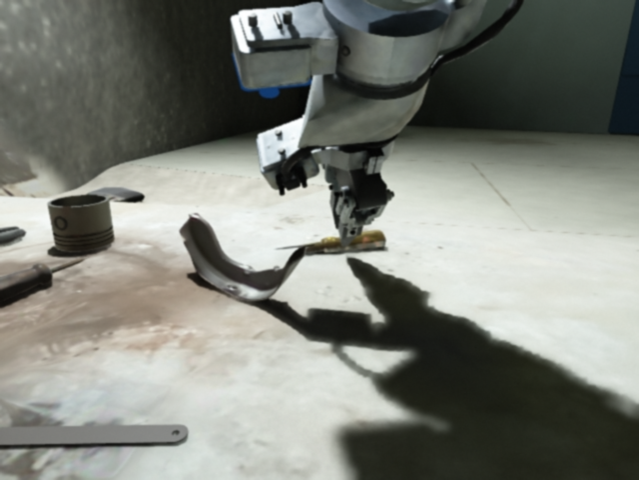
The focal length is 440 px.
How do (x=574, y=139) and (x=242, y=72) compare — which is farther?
(x=574, y=139)

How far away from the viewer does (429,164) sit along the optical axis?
1.104 metres

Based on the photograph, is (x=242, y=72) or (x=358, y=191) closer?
(x=242, y=72)

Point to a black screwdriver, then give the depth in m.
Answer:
(32,275), 0.385 m

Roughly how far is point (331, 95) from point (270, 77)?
1.67 inches

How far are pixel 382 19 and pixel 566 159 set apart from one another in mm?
1166

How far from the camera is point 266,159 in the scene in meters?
0.336

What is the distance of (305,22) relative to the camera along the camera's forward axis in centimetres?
25.6

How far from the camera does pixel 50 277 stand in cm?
39.8

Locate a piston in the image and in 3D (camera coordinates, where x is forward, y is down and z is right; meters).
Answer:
(86, 217), at (0.475, -0.024, -0.251)

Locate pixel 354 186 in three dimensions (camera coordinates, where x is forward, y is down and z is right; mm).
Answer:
(350, -42, 28)

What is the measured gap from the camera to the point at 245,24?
0.250 metres

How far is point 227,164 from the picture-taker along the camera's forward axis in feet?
3.498

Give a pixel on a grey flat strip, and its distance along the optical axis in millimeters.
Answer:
(40, 432), 227 millimeters

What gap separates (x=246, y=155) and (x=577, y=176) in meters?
0.813

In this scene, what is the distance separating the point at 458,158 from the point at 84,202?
971 mm

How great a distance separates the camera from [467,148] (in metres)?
1.435

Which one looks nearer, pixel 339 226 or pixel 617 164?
pixel 339 226

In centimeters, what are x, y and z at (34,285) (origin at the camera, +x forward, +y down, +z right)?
(38.8, 4.0, -25.0)

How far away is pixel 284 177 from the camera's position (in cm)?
33.0
